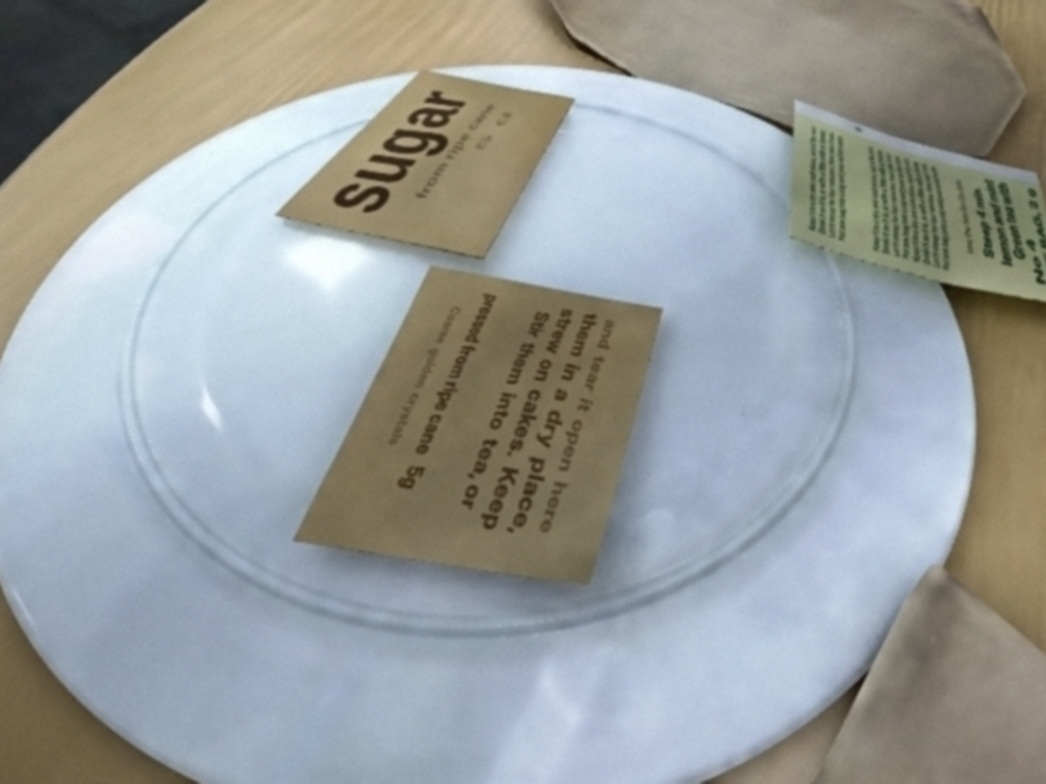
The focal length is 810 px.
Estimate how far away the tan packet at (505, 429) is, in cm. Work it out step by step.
True span ≈ 4.5 cm
Opposite edges: (362, 403), (625, 452)
Apparent span = sqrt((625 - 362)^2 + (452 - 403)^2) = 268 px
Depth = focal length * true span / apparent span = 810 * 4.5 / 268 = 13.6 cm
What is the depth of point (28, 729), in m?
0.12
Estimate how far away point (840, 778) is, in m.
0.12
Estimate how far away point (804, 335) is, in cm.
15.7
